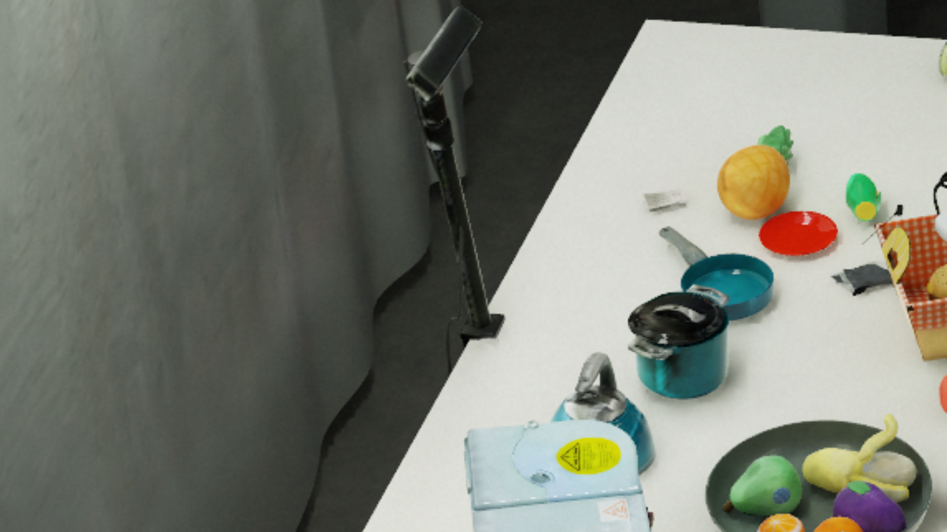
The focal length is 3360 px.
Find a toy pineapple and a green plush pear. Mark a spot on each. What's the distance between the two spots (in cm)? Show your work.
Toy pineapple: pixel (747, 177), depth ≈ 418.1 cm
Green plush pear: pixel (772, 483), depth ≈ 369.2 cm
Difference in the image plane ≈ 35.4 cm
Depth difference = 418.1 - 369.2 = 48.9 cm
Total distance = √(difference in the image plane² + depth difference²) = √(35.4² + 48.9²) = 60.4 cm
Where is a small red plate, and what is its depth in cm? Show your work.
Location: (797, 225)
Edge pixels: (758, 233), (837, 233)
Apparent size = 837 - 758 = 79 px
Real size ≈ 9.8 cm
Depth = focal length · real size / apparent size = 3360 · 9.8 / 79 = 416.8 cm
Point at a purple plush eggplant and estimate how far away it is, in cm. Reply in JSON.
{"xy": [865, 501], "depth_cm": 363.3}
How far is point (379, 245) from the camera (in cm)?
543.6
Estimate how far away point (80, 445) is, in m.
4.16
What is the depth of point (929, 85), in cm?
443.6
